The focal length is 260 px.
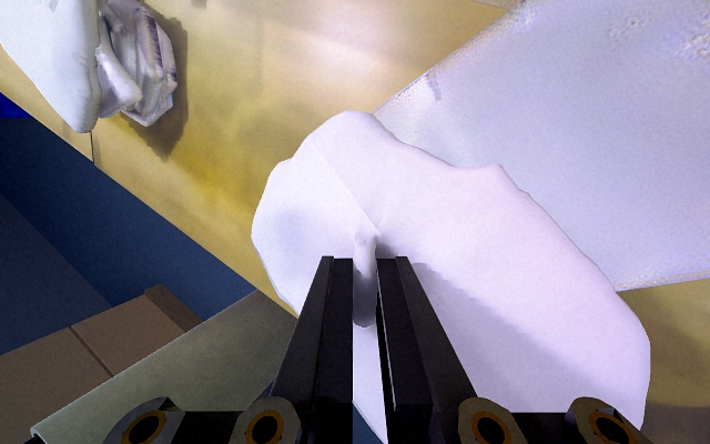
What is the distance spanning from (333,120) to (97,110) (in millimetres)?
369

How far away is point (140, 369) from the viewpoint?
0.34 metres

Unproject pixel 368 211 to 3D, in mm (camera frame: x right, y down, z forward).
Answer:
(6, -4, 111)

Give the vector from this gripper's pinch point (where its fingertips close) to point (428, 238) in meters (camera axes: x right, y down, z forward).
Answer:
(0.027, -0.018, 0.005)

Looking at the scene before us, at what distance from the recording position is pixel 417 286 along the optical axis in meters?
0.08

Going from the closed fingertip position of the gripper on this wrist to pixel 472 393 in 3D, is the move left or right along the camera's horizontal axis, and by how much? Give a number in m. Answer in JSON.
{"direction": "right", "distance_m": 0.020}

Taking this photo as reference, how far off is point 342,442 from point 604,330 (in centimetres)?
10.6

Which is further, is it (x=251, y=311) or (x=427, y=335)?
(x=251, y=311)

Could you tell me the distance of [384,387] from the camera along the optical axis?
2.87 inches

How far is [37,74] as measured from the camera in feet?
1.08

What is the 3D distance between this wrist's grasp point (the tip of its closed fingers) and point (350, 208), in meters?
0.03

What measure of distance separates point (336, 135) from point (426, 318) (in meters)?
0.09

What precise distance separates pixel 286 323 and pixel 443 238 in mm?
440

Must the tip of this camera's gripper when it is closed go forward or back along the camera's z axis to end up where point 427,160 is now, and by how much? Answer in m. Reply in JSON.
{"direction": "forward", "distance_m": 0.022}

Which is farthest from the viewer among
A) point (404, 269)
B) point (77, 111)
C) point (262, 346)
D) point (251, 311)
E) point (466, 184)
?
point (251, 311)

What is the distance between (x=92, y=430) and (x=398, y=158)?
405 millimetres

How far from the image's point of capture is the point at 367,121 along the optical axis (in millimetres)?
134

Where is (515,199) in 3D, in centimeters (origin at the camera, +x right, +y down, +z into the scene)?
(6.9, -1.0, 11.2)

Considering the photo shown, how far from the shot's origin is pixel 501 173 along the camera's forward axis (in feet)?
0.39

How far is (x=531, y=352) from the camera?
97 millimetres

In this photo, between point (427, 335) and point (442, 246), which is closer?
point (427, 335)

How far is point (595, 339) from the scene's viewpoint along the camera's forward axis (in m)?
0.10

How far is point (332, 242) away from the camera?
12.0 centimetres

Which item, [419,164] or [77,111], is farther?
[77,111]

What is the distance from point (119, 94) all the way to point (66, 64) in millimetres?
47

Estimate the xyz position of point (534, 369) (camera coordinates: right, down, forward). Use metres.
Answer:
(0.067, 0.055, 0.097)

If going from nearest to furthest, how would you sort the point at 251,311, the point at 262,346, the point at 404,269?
1. the point at 404,269
2. the point at 262,346
3. the point at 251,311
